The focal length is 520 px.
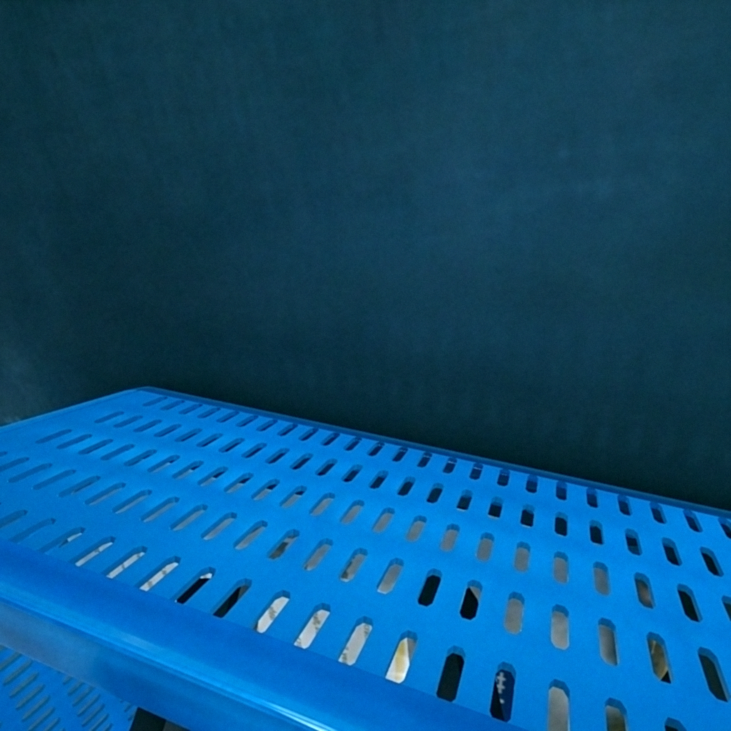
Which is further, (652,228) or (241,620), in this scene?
(652,228)

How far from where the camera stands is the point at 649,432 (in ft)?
0.457

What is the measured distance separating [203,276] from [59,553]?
95 mm

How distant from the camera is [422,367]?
154 millimetres

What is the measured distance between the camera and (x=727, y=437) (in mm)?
133

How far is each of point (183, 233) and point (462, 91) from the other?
0.304 feet

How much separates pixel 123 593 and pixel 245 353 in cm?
11.3

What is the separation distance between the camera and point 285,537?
109 mm

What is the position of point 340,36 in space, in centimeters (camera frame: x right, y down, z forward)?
(-0.6, -7.7, 12.2)

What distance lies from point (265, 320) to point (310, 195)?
0.043 meters

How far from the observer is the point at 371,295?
15.0 centimetres

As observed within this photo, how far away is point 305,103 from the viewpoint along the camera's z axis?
132 mm

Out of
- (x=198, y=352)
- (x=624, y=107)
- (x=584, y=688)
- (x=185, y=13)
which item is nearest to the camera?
(x=584, y=688)

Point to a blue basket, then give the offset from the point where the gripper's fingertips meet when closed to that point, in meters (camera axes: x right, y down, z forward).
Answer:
[263,684], offset (-0.003, -0.016, -0.057)

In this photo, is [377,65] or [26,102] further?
[26,102]

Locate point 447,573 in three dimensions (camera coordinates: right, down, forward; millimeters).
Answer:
(16, 40, 101)

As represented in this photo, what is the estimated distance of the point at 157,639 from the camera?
63 mm

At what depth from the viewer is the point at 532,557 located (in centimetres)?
10.8
